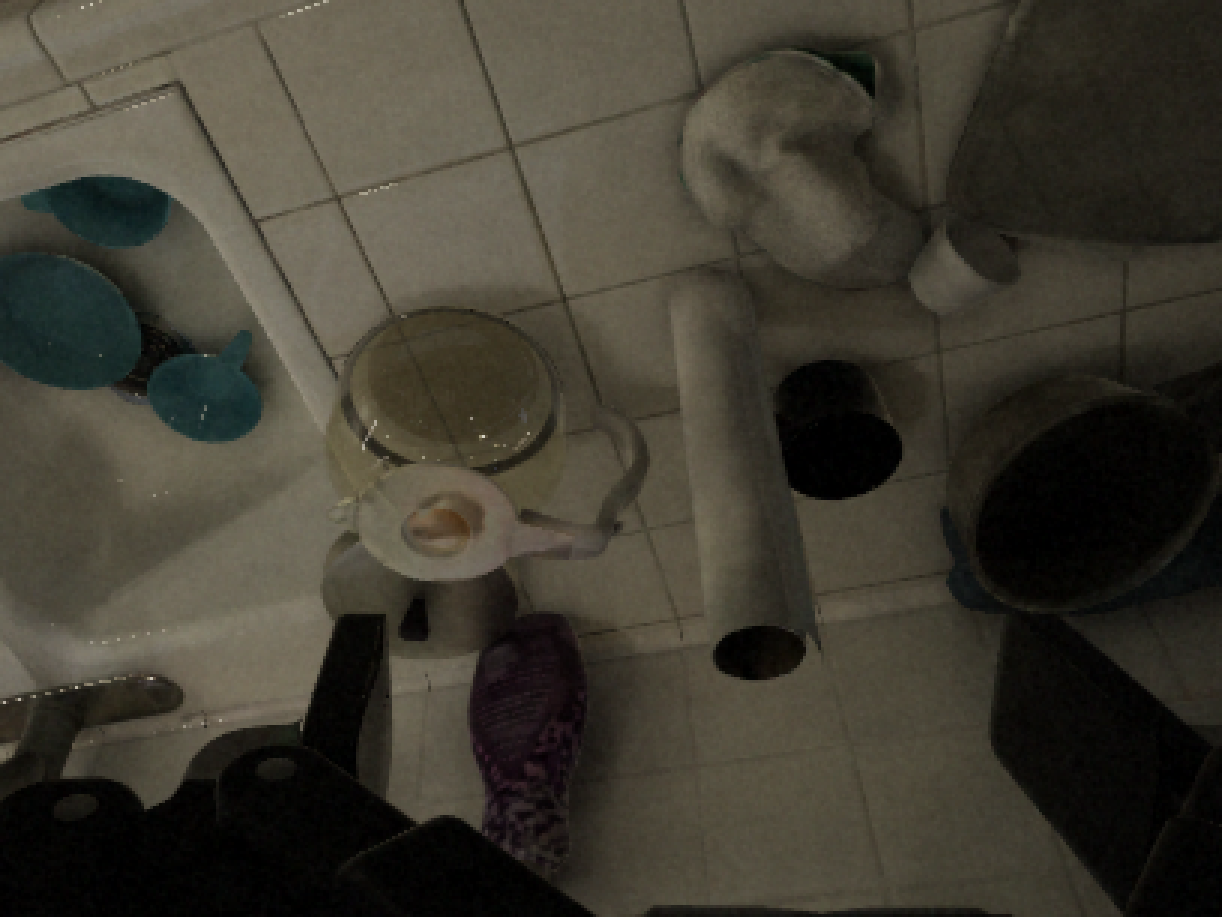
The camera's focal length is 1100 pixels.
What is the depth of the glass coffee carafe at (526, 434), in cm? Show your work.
Actual span ≈ 20.0 cm
Edge pixels: (338, 385), (649, 466)
Span in the image = sqrt((649 - 338)^2 + (466 - 385)^2) = 321 px
Distance from the camera = focal length * actual span / span in the image = 1100 * 20.0 / 321 = 68.5 cm
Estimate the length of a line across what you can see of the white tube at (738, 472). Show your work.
Actual span ≈ 5.0 cm
Edge pixels: (689, 481), (784, 465)
Span in the image = sqrt((784 - 689)^2 + (481 - 465)^2) = 96 px
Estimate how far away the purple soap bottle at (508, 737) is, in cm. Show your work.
Actual span ≈ 9.2 cm
Edge pixels: (467, 732), (580, 747)
Span in the image = sqrt((580 - 467)^2 + (747 - 732)^2) = 114 px
Distance from the camera = focal length * actual span / span in the image = 1100 * 9.2 / 114 = 88.8 cm
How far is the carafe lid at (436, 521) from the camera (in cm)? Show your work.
Actual span ≈ 11.8 cm
Edge pixels: (330, 521), (529, 521)
Span in the image = 529 - 330 = 199 px
Distance from the camera = focal length * actual span / span in the image = 1100 * 11.8 / 199 = 65.2 cm
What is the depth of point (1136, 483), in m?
0.77
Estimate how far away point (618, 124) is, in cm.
63.2
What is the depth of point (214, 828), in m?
0.11
